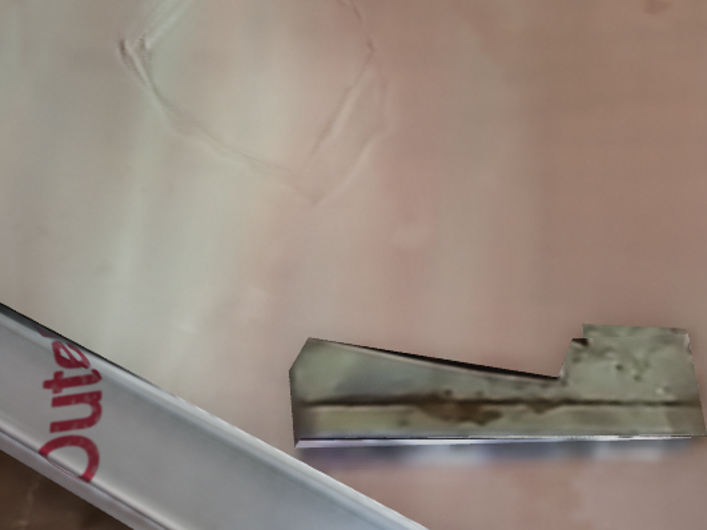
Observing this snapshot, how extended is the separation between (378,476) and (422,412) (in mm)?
23

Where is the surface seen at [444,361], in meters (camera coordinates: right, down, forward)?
(0.027, 0.029, 0.345)

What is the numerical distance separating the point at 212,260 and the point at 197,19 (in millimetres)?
115

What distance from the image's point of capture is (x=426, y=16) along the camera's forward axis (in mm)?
429

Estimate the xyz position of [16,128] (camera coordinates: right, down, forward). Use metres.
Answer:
(-0.126, -0.051, 0.420)

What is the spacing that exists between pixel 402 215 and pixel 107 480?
138 millimetres

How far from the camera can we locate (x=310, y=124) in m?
0.405

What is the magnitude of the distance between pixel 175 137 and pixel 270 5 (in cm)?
7.1

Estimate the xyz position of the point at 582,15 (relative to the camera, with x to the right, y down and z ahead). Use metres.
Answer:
(0.084, -0.091, 0.420)

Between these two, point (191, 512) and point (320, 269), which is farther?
point (320, 269)

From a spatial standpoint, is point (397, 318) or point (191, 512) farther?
point (397, 318)

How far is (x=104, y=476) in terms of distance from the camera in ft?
0.965

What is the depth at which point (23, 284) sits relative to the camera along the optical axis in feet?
1.248

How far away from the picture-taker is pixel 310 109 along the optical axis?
16.12 inches

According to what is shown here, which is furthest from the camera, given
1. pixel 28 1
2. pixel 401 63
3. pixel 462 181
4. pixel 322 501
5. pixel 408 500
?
pixel 28 1

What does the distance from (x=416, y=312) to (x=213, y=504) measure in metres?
0.102

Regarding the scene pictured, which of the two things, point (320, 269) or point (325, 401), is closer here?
point (325, 401)

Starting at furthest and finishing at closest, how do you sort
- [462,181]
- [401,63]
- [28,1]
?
1. [28,1]
2. [401,63]
3. [462,181]

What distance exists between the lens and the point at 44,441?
30.1 cm

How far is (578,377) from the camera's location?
33.7cm

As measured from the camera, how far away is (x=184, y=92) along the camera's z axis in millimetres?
421

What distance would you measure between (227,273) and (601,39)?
16.0 centimetres

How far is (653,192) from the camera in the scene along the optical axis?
37.4cm
